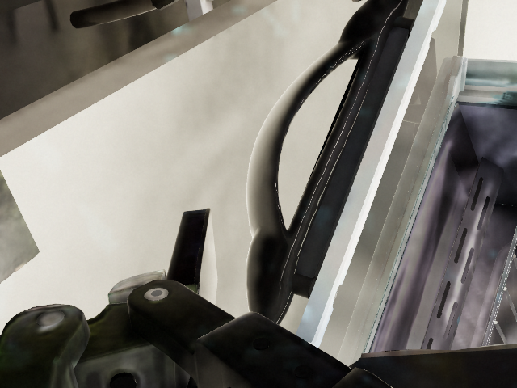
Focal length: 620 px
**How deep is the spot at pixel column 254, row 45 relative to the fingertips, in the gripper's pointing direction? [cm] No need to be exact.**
About 11 cm.

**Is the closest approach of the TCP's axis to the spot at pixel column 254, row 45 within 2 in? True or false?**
True.

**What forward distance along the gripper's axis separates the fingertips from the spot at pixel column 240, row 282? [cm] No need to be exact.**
About 9 cm.

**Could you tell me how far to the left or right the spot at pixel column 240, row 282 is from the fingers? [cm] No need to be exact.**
4 cm to the left, approximately.

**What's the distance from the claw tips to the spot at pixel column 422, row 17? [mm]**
About 84 mm from the spot at pixel column 422, row 17.

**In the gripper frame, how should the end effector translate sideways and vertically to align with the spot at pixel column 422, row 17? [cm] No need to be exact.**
Move the gripper 3 cm to the right and 4 cm up.

